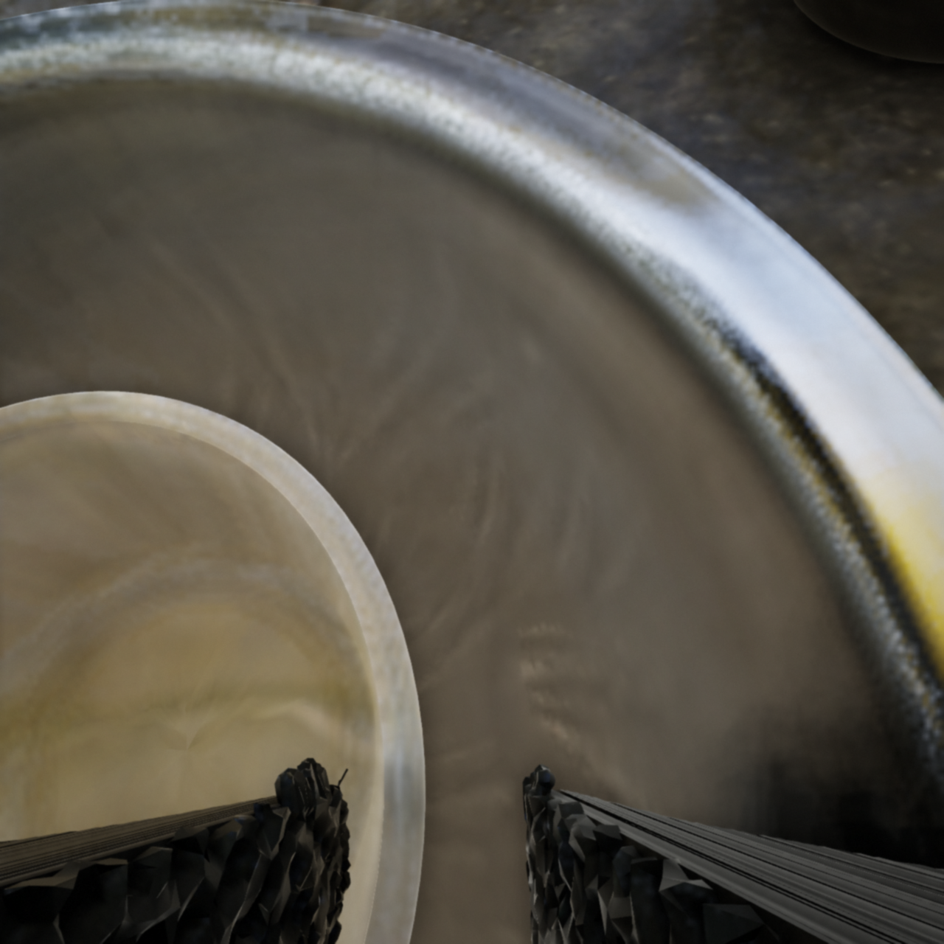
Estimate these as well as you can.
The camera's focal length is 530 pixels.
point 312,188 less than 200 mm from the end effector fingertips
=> yes
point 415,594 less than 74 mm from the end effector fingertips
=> yes
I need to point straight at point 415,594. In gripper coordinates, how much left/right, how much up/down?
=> 7 mm left, 25 mm up
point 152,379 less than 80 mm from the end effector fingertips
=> no
